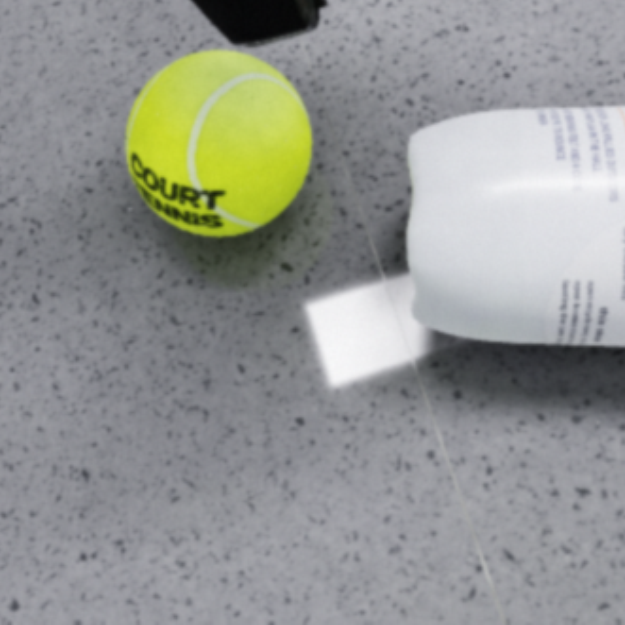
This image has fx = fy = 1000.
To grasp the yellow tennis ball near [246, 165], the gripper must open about 6.4 centimeters.
